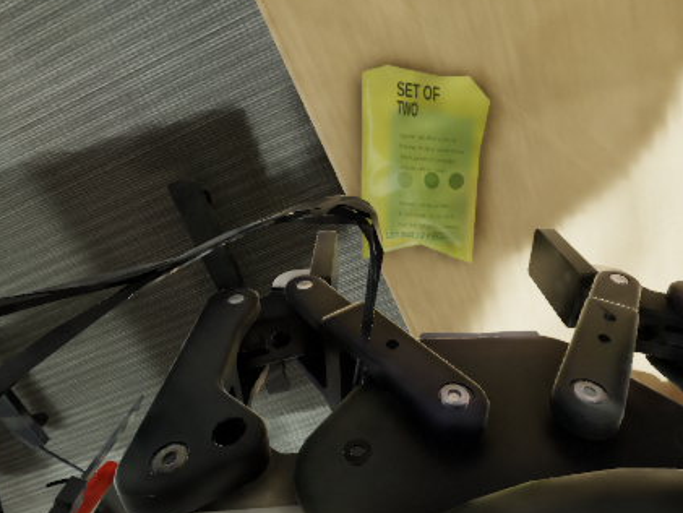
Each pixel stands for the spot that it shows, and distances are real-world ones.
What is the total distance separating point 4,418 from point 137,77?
3.664 feet

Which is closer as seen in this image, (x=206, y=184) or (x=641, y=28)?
(x=641, y=28)

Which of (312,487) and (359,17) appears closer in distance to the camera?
(312,487)

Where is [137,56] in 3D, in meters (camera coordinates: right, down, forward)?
(-0.437, -0.438, 0.881)

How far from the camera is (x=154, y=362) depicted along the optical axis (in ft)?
4.232

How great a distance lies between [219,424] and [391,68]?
0.158m

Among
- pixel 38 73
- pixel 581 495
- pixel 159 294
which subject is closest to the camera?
pixel 581 495

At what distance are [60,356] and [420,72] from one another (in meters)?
1.461

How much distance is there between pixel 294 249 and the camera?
1086 mm

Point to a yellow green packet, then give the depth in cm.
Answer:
(437, 150), 18.8 cm

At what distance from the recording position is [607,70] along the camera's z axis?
0.574 feet

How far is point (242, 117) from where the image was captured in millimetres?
930

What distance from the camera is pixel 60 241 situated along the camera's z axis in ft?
3.622

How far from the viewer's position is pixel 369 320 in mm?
86

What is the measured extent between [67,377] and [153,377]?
0.260 m

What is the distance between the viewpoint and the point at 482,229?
0.710 feet

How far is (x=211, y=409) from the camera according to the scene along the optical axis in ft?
0.261

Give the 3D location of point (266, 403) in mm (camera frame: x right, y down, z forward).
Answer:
(-234, 475, 1357)
